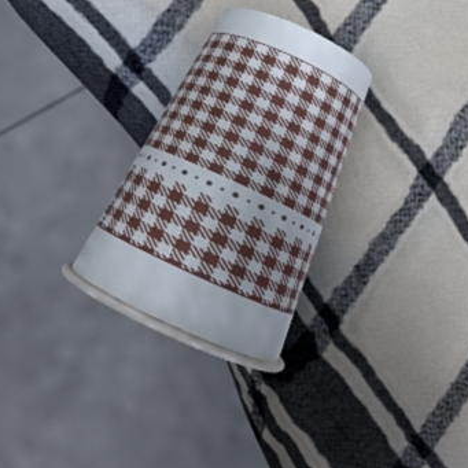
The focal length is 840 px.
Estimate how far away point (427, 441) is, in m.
0.286
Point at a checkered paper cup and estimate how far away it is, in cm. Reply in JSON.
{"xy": [228, 157], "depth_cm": 23.3}
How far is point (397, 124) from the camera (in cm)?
28.8
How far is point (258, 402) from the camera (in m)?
0.297
